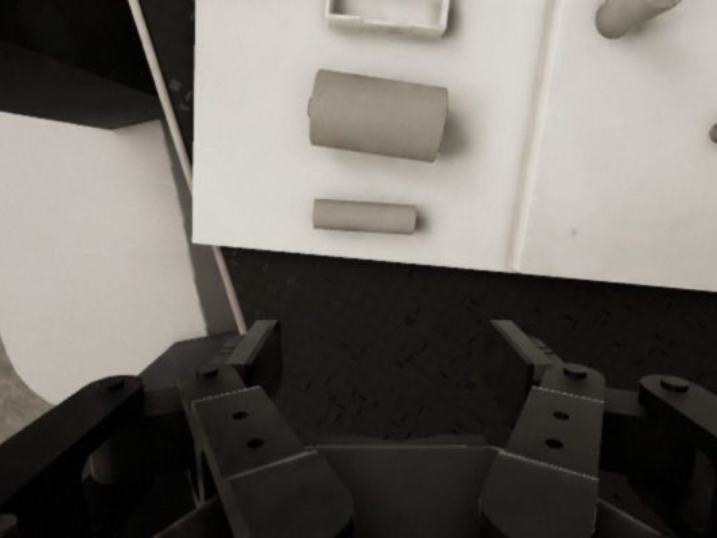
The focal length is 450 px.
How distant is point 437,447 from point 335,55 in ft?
0.64

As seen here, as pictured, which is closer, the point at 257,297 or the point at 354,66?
the point at 354,66

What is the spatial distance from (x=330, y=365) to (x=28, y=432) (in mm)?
184

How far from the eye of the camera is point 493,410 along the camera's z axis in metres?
0.26

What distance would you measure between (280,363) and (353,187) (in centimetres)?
11.2

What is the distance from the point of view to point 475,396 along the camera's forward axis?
0.26 m

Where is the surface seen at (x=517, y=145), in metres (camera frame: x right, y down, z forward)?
(0.079, -0.061, 0.223)

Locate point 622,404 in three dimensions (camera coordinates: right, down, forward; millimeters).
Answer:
(57, 29, 97)

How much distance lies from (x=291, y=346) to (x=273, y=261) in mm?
49

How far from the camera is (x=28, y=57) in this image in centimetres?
37.3

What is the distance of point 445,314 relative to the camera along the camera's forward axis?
0.25 metres

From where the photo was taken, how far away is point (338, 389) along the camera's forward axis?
0.851 feet

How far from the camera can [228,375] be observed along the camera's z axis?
10.1 cm

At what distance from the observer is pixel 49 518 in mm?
71

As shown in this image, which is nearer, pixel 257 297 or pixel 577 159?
pixel 577 159

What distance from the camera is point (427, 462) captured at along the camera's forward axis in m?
0.07

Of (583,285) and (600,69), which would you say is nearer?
(600,69)

